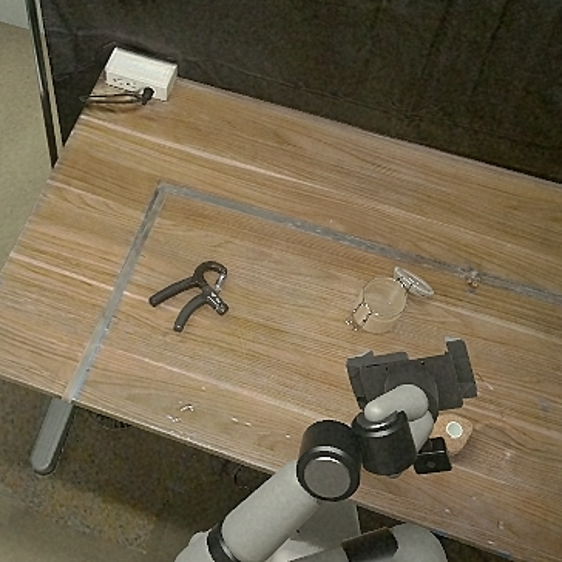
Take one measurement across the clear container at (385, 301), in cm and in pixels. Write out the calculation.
Actual size ≈ 8.5 cm
Endpoints: (368, 281), (399, 318)
Size in the image = √((399 - 368)² + (318 - 281)²) = 48 px
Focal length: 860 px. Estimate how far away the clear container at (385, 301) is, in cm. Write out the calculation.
Distance from the camera = focal length × actual size / size in the image = 860 × 8.5 / 48 = 152.3 cm
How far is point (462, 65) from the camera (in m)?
1.56
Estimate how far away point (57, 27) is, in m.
1.81
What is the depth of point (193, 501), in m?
2.23
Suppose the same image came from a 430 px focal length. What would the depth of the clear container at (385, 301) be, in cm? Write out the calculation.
Distance from the camera = focal length × actual size / size in the image = 430 × 8.5 / 48 = 76.1 cm
